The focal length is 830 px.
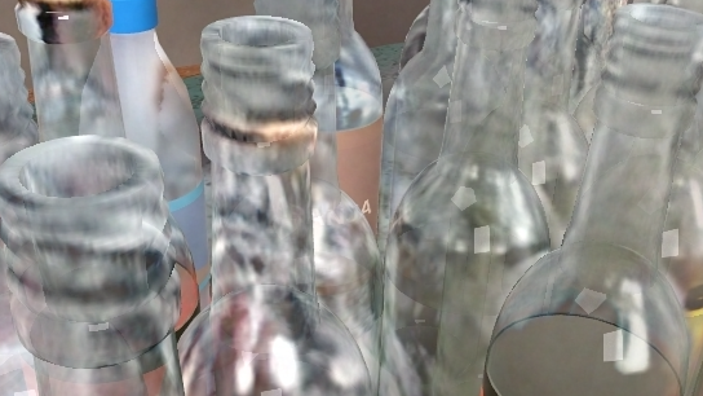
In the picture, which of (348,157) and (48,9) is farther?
(348,157)

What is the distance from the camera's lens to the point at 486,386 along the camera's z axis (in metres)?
0.290

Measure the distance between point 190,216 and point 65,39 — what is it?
8.07 inches

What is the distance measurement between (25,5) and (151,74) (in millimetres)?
161

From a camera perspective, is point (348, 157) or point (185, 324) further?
point (348, 157)

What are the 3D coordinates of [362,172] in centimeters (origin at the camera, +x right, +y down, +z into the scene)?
(0.6, -1.4, 47.6)

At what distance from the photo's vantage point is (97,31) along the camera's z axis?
25.3 cm

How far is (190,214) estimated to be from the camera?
1.458 ft

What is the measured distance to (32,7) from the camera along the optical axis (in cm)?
24.5

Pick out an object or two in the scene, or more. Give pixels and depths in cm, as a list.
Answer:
- glass bottle [598,298]: 25.5 cm

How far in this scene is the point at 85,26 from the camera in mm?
249

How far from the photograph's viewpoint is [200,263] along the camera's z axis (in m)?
0.466

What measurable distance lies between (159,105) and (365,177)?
128 mm

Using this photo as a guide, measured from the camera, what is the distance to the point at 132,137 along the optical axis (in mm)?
409

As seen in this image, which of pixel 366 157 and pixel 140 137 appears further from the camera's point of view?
pixel 366 157

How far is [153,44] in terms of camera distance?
41.0 centimetres

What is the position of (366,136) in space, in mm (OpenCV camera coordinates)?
(8, -34, 466)

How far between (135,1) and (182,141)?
0.073m
